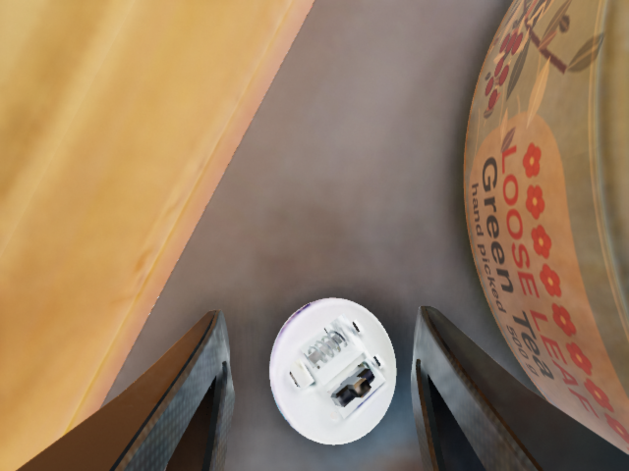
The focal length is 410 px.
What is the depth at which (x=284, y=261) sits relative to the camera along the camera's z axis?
0.381 ft

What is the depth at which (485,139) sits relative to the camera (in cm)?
9.8

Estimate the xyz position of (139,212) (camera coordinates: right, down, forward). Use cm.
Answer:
(-4.2, -0.5, 9.6)

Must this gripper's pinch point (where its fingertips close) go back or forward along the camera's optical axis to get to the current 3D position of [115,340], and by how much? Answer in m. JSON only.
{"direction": "forward", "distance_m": 0.024}

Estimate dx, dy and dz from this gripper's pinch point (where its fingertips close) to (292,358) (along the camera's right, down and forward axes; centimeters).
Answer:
(-0.6, 0.5, -0.6)

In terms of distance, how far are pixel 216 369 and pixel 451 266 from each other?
0.226ft

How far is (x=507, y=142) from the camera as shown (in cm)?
8.5

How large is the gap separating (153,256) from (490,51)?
110 millimetres

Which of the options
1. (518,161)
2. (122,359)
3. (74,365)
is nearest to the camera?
(518,161)

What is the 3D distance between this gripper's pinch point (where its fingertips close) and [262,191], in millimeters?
43

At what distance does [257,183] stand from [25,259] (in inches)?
2.43

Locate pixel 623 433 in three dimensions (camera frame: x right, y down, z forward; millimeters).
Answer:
(56, 36, 73)

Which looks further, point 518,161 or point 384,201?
point 384,201

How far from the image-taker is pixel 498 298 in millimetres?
102

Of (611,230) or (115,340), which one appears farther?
(115,340)

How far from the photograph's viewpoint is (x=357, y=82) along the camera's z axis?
0.116 metres

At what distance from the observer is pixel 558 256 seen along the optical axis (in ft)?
0.229

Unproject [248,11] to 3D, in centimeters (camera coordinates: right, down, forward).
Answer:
(-1.6, -5.4, 9.7)

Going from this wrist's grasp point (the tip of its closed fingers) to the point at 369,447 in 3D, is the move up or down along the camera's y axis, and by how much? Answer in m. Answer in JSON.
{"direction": "down", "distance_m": 0.037}

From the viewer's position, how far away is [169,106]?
85 mm

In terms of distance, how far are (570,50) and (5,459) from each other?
0.143 metres

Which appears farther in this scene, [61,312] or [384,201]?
[384,201]

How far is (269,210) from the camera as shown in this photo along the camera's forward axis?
11.6 centimetres

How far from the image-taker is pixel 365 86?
0.380ft

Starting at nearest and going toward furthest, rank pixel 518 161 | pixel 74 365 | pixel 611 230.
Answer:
1. pixel 611 230
2. pixel 518 161
3. pixel 74 365

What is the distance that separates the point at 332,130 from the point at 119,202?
60 millimetres

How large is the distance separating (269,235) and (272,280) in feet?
0.043
